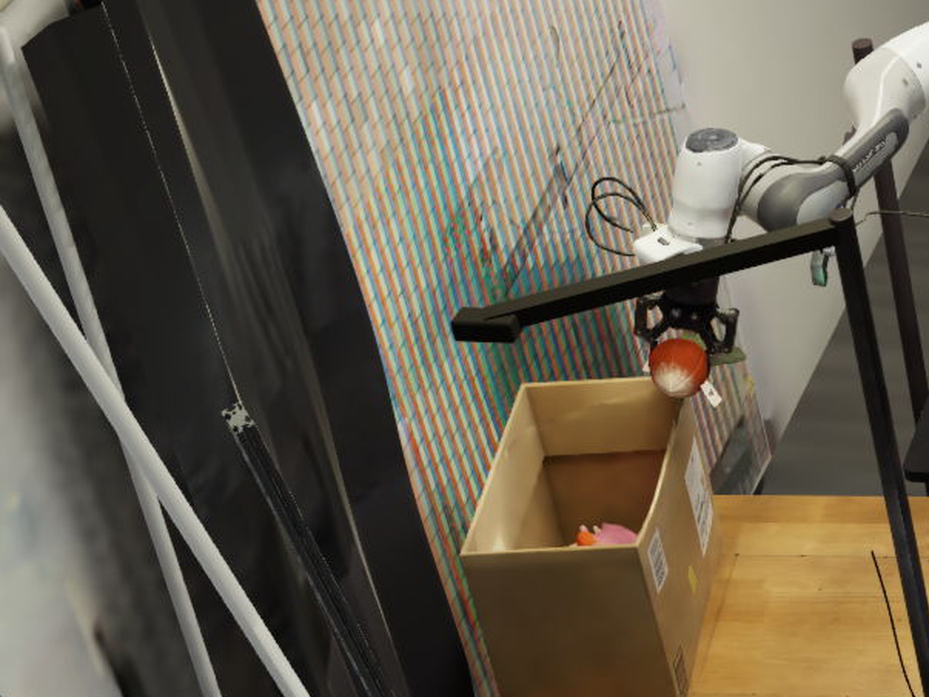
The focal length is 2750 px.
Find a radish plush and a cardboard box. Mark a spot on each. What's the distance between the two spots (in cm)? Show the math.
Radish plush: at (674, 375), depth ≈ 378.4 cm
Cardboard box: at (578, 602), depth ≈ 377.1 cm
Difference in the image plane ≈ 33.7 cm
Depth difference = 378.4 - 377.1 = 1.3 cm
Straight-line distance = sqrt(difference in the image plane^2 + depth difference^2) = sqrt(33.7^2 + 1.3^2) = 33.7 cm
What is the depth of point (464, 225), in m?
4.355
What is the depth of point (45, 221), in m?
3.386
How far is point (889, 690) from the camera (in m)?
3.824
